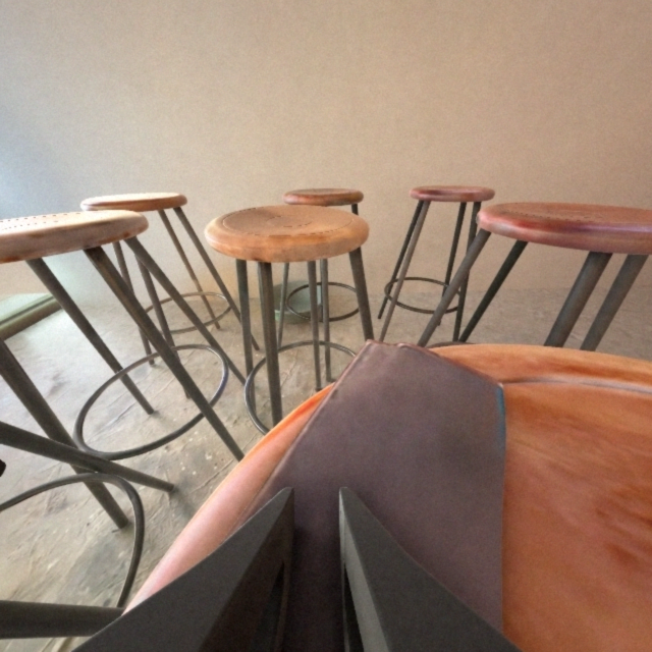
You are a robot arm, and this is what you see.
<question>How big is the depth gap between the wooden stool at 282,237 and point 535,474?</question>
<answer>That's about 24.4 cm.</answer>
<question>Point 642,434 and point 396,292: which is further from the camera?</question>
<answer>Point 396,292 sits farther back.</answer>
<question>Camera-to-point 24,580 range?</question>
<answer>About 56.5 cm from the camera.</answer>
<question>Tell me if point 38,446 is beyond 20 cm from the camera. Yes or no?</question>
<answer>yes</answer>
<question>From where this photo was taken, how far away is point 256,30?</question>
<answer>99.6 cm from the camera.</answer>
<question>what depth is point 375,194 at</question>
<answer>Somewhere near 139.5 cm.</answer>
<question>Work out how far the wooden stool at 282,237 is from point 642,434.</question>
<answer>34.6 cm</answer>
